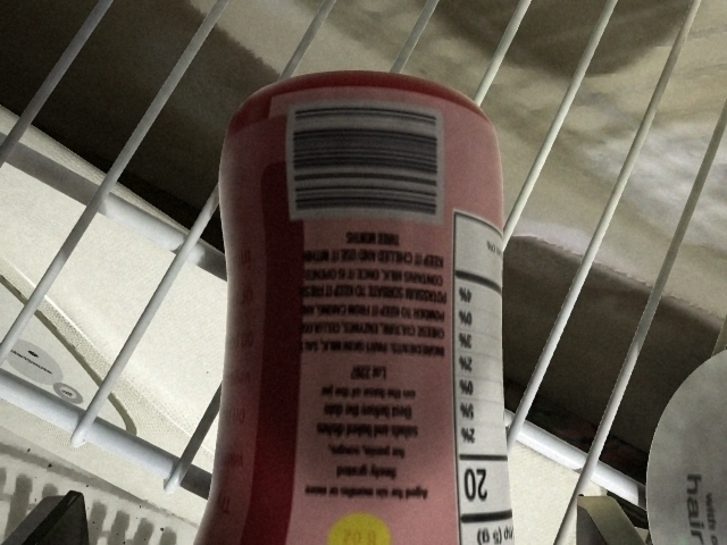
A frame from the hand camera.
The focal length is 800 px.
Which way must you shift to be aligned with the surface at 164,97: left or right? Left for the surface at 164,97.
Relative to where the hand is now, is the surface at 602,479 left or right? Easy: right.
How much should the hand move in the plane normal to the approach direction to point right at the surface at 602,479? The gripper should go 2.9 in to the right and 1.0 in down.
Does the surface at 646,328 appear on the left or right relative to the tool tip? Hmm, right.
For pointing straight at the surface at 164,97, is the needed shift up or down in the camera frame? Needs to go up.
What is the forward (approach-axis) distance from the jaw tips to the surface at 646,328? The surface at 646,328 is 3.3 in ahead.
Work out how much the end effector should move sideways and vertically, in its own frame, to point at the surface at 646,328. The alignment correction needed for the surface at 646,328 in the gripper's frame is 3.5 in to the right and 0.5 in up.
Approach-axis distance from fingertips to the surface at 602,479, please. Something like 2.7 in.
